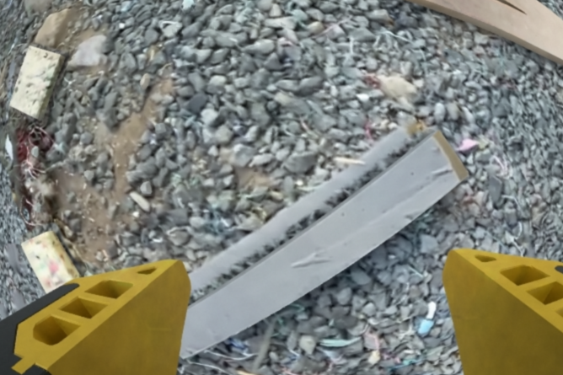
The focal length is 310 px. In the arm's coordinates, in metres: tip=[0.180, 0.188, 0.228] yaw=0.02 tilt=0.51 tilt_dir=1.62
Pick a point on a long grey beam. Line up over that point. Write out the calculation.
Long grey beam: pixel (392, 201)
Spot straight below the gripper: (317, 204)
Error right in the image ~ 0.082 m
Error up in the image ~ 0.001 m
Image right, in the arm's axes = (cos(yaw), sin(yaw)) = (cos(0.02), sin(0.02)) = (1.000, 0.020)
Image up, in the arm's axes = (-sin(yaw), cos(yaw)) = (-0.020, 1.000)
Move = error right * image right + error up * image up = 0.082 * (1.000, 0.020) + 0.001 * (-0.020, 1.000) = (0.082, 0.003) m
New position = tip + move = (0.180, 0.188) + (0.082, 0.003) = (0.262, 0.191) m
Length of the move = sqrt(0.082**2 + 0.003**2) = 0.082 m
Already lined up (within 0.02 m)? 0.082 >= 0.02, so no
